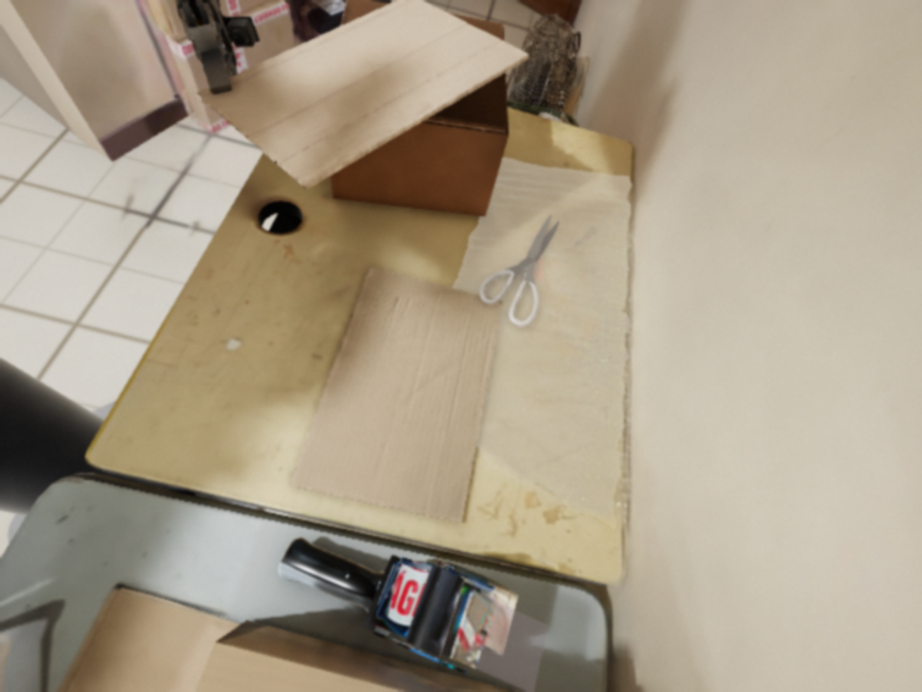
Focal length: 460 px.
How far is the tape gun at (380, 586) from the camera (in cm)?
41.8
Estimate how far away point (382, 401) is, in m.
0.557
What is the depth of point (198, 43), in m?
0.506
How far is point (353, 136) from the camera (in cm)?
45.1
